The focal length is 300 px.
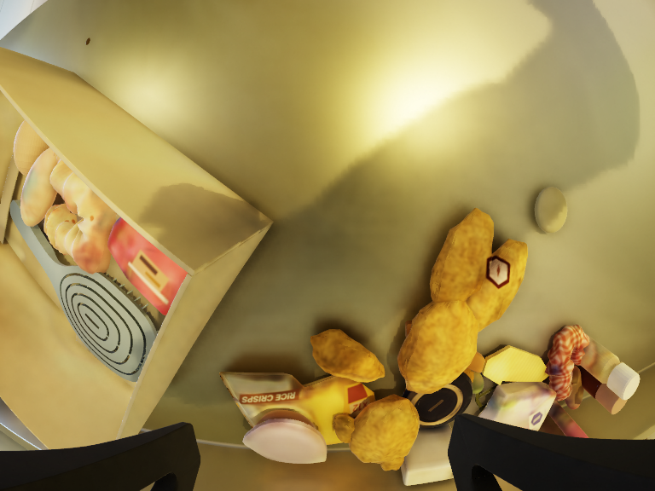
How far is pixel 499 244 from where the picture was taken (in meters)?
0.22

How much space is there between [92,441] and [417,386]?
0.878 feet

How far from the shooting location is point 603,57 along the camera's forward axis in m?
0.18

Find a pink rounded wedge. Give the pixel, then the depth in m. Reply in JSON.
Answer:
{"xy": [279, 442], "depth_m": 0.218}

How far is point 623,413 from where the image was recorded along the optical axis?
20.0 centimetres

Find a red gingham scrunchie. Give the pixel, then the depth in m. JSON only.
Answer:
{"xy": [559, 378], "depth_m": 0.224}

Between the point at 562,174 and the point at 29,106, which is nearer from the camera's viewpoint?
the point at 29,106

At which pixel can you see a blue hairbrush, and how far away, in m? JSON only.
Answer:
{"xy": [113, 321], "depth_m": 0.192}

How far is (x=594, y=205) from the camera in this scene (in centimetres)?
21.3

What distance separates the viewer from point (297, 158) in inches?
8.60

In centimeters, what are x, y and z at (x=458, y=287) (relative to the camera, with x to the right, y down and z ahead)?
(9.4, 3.0, 20.3)

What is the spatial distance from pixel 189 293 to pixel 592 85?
37.2 centimetres

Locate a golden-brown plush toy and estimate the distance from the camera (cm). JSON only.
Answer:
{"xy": [464, 283], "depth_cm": 20.1}

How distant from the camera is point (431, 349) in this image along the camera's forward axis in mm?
203

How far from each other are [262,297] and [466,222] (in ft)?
0.55

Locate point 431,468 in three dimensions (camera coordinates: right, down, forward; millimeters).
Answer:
(90, 194, 204)

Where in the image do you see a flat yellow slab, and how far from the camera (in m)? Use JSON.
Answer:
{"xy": [525, 365], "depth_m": 0.234}

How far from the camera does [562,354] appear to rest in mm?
220

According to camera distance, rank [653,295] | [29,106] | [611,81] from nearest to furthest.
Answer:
[29,106]
[611,81]
[653,295]

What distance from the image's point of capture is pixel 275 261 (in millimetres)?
233

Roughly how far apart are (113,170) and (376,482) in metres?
0.31

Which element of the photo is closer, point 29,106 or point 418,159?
point 29,106
